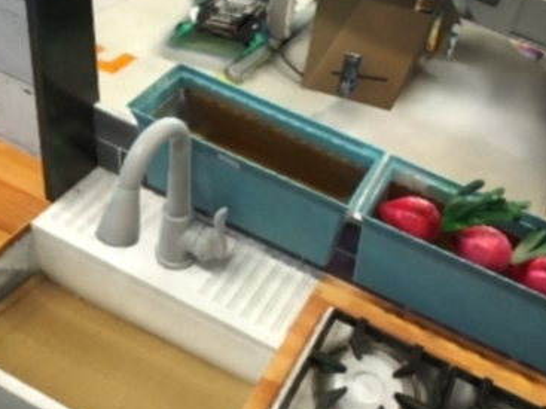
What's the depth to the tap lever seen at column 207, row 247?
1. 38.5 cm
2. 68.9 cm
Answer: 2
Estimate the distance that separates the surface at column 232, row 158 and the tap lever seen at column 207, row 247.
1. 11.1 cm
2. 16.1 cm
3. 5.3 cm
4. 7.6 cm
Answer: 1
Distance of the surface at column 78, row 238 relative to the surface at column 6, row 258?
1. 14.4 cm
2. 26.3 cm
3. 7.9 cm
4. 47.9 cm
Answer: 3
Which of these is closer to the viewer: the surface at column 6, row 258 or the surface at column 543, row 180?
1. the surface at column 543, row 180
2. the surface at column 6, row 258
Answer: 2
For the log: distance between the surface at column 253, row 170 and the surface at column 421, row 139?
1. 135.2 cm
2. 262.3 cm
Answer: 1
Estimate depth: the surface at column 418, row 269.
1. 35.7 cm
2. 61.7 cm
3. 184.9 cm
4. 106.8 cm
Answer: 2
